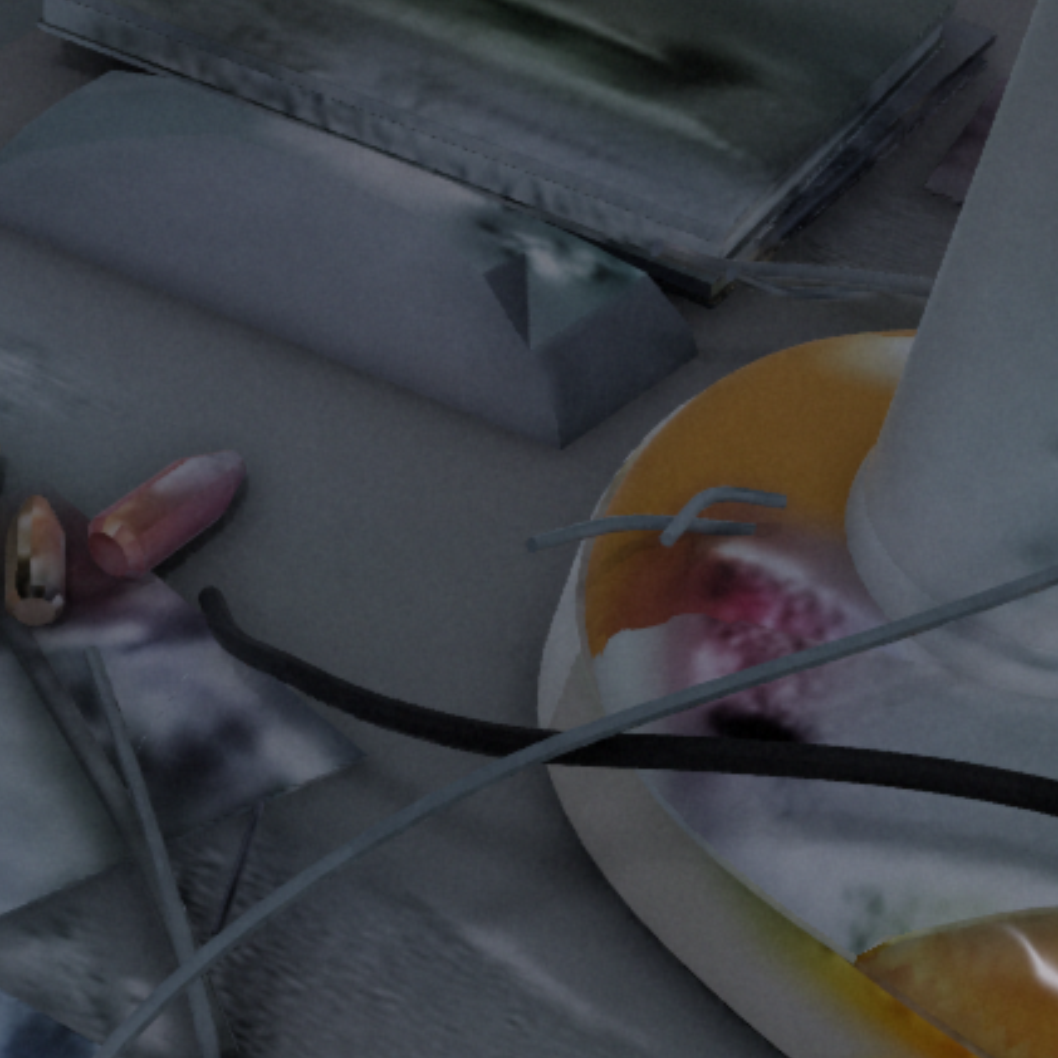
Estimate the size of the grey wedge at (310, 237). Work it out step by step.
Real size ≈ 17.6 cm
Edges: (28, 123), (661, 379)
Size in the image = √((661 - 28)² + (379 - 123)²) = 683 px
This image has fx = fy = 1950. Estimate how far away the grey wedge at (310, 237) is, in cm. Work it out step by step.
Distance = focal length · real size / size in the image = 1950 · 17.6 / 683 = 50.2 cm
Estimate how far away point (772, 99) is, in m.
0.55
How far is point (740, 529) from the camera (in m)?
0.39
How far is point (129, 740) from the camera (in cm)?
39.3
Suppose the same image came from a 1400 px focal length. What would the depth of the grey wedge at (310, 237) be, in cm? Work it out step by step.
Distance = focal length · real size / size in the image = 1400 · 17.6 / 683 = 36.1 cm
